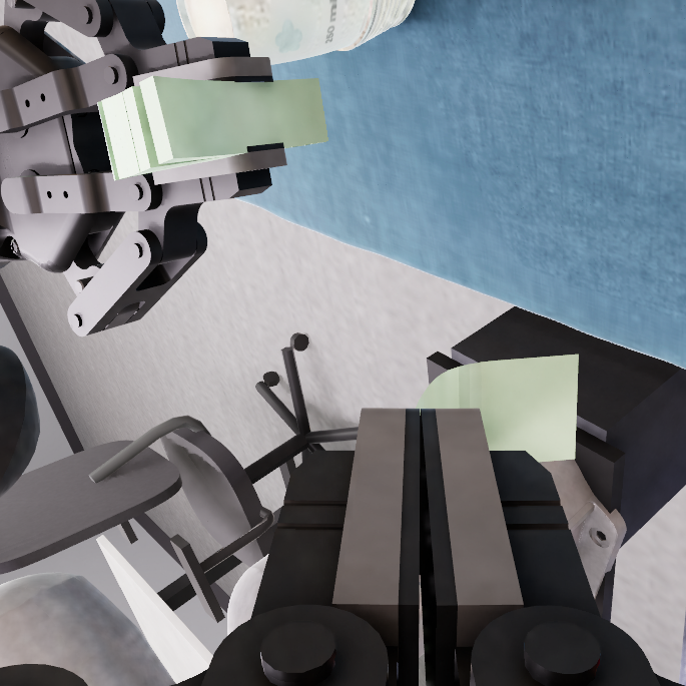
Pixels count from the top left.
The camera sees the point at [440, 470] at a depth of 8.0 cm.
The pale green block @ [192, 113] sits 21.7 cm from the camera.
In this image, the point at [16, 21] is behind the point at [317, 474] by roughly 20.3 cm.
